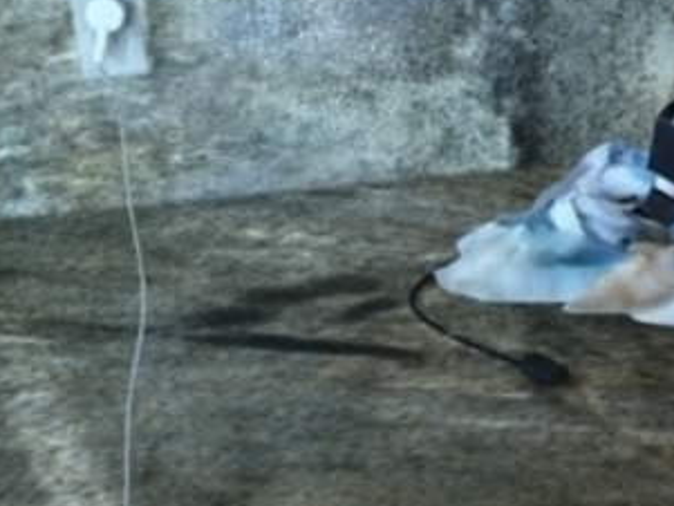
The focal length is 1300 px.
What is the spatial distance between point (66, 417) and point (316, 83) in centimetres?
47.4

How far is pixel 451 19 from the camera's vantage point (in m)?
1.318

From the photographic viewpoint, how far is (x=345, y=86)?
1.341m

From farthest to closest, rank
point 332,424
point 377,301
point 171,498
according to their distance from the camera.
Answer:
point 377,301, point 332,424, point 171,498

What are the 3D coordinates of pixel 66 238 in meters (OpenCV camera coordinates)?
(-0.282, -0.015, 1.330)

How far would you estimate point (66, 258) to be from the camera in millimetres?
1289

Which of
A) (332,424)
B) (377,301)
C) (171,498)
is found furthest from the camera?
(377,301)

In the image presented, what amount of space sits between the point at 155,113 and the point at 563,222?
602 millimetres

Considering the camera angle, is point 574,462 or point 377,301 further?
point 377,301

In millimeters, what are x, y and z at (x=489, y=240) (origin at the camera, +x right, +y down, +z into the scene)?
(98, -8, 861)

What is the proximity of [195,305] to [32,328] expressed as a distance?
15.2 centimetres

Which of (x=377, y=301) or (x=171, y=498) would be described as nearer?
(x=171, y=498)

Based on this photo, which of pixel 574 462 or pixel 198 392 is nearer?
pixel 574 462

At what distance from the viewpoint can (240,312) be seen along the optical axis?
117.0 centimetres

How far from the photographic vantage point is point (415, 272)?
3.990 ft

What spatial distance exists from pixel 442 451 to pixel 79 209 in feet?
1.896

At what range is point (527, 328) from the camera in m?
1.117

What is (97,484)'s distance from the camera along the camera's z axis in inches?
37.59

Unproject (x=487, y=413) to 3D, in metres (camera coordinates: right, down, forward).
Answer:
(0.113, 0.122, 1.010)

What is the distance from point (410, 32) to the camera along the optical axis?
1.321 metres

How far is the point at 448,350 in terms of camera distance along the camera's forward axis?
109.2 cm

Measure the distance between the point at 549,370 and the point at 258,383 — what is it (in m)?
0.231

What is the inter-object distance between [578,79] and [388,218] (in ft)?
0.805
